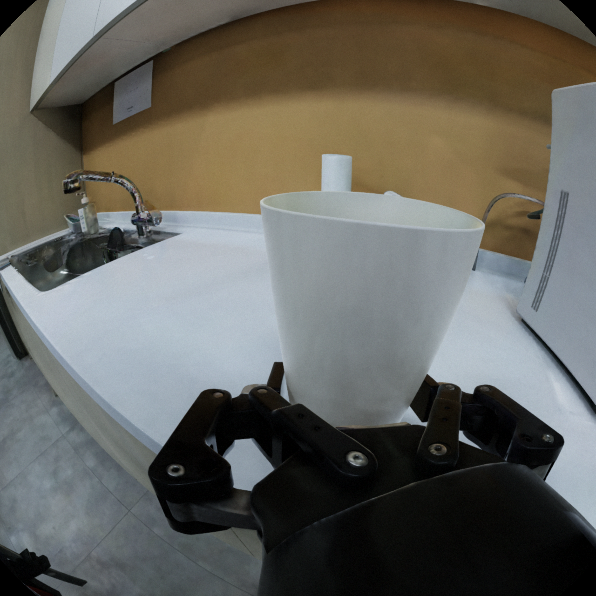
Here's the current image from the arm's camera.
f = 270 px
shallower of the surface at (484,399) and the soap bottle at (92,226) ... the surface at (484,399)
shallower of the white cup at (367,280) and the faucet at (153,217) ... the white cup
shallower of the surface at (255,56) and the surface at (558,340) ... the surface at (558,340)
shallower of the surface at (437,423) and the surface at (95,144) ... the surface at (437,423)
shallower of the surface at (267,96) and the surface at (312,237) ... the surface at (312,237)
